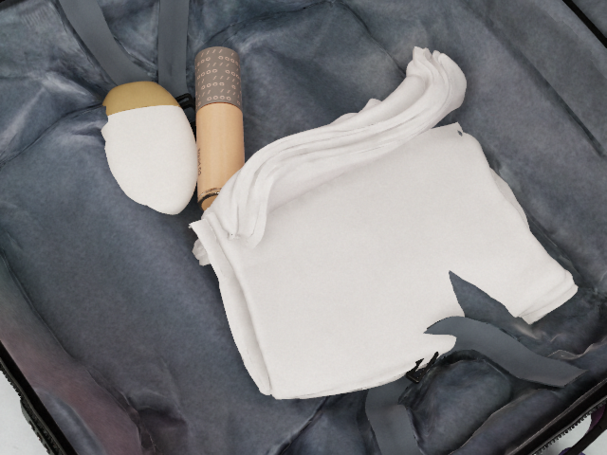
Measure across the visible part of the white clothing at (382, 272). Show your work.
Actual size ≈ 15.8 cm
Edge pixels: (306, 130), (429, 360)
Apparent size = sqrt((429 - 306)^2 + (360 - 130)^2) = 261 px
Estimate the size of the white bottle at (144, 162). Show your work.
Actual size ≈ 5.7 cm
Edge pixels: (111, 169), (197, 153)
Apparent size = sqrt((197 - 111)^2 + (169 - 153)^2) = 87 px
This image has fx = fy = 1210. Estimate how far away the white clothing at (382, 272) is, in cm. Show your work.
Distance = focal length * actual size / apparent size = 1210 * 15.8 / 261 = 73.2 cm
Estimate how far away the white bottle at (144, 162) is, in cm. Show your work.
Distance = focal length * actual size / apparent size = 1210 * 5.7 / 87 = 79.3 cm
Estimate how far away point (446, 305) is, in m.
0.753
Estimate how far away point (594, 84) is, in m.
0.755
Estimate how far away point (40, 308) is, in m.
0.753
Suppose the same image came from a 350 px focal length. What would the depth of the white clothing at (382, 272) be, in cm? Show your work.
Distance = focal length * actual size / apparent size = 350 * 15.8 / 261 = 21.2 cm
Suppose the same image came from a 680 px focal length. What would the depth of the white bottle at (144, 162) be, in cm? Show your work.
Distance = focal length * actual size / apparent size = 680 * 5.7 / 87 = 44.6 cm
